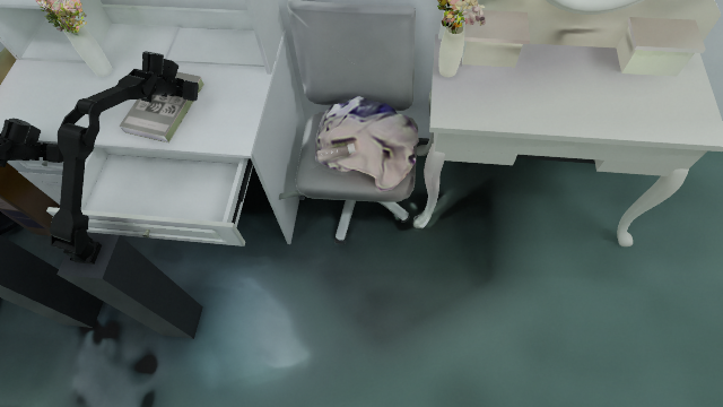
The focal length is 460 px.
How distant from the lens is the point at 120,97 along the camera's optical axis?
1.31 metres

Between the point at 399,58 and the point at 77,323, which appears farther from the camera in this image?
the point at 77,323

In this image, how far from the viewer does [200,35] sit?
1.80 meters

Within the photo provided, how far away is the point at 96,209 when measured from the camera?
5.250 feet

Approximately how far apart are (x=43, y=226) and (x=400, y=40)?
183.3 cm

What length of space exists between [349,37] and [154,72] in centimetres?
70.9

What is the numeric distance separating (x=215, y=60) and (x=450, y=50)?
0.86 meters

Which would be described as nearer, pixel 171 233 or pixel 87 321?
pixel 171 233

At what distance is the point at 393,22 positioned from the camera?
5.511 ft

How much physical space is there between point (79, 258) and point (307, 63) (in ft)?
3.51

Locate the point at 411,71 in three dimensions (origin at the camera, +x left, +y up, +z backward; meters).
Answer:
(-0.200, 0.522, -1.841)

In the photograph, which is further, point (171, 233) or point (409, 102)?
point (409, 102)

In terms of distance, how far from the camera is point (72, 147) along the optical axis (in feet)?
3.95

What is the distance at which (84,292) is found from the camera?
196.0 centimetres

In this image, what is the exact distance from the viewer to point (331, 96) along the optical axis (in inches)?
77.75

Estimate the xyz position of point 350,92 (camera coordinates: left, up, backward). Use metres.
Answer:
(0.045, 0.466, -1.943)

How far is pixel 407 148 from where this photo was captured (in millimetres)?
1894
